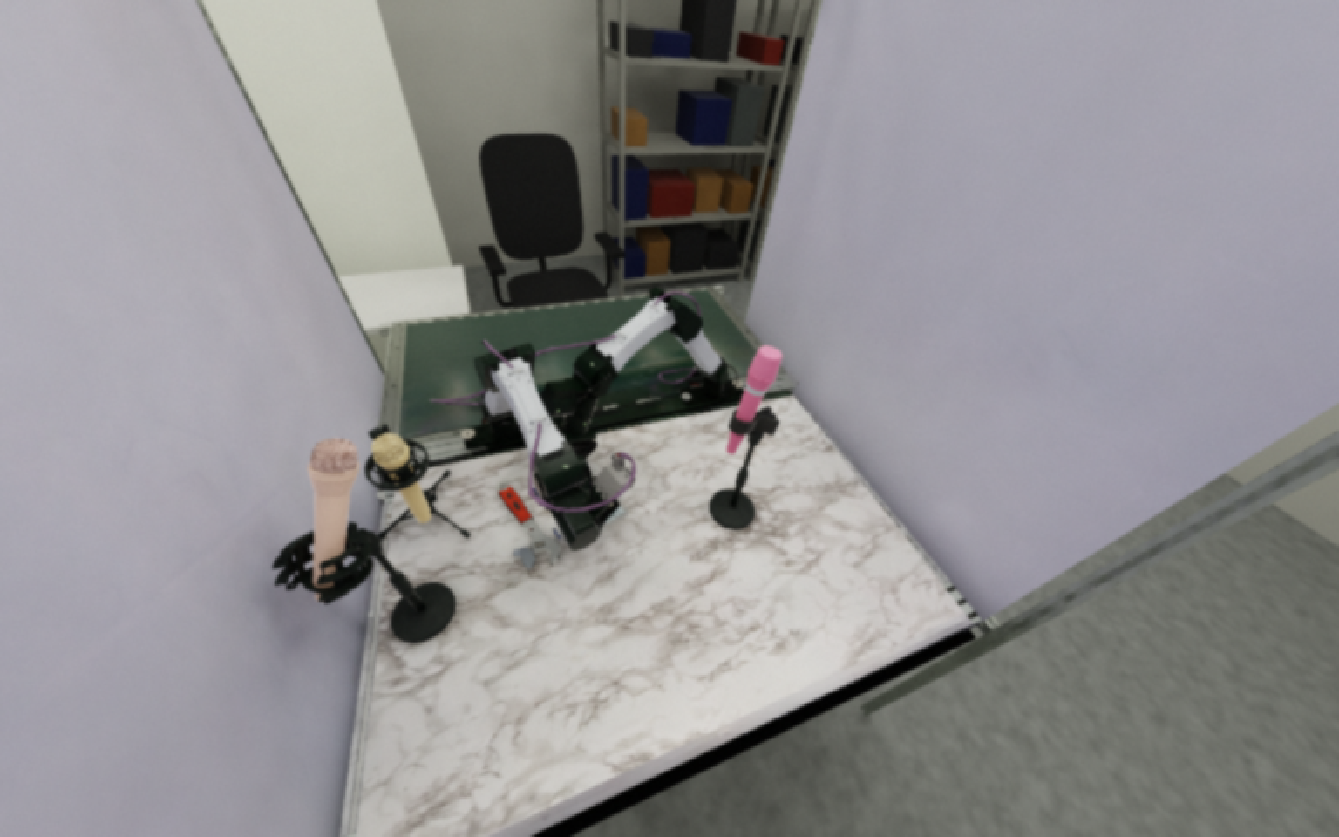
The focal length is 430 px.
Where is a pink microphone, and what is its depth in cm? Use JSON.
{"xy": [766, 354], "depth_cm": 70.0}
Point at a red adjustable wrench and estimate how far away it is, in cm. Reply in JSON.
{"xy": [551, 546], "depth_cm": 92.5}
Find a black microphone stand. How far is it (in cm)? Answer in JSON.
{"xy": [724, 503], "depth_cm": 103.4}
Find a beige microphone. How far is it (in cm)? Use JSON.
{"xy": [335, 475], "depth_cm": 52.4}
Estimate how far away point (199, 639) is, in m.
0.464
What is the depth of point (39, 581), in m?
0.333
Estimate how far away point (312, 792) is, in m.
0.592
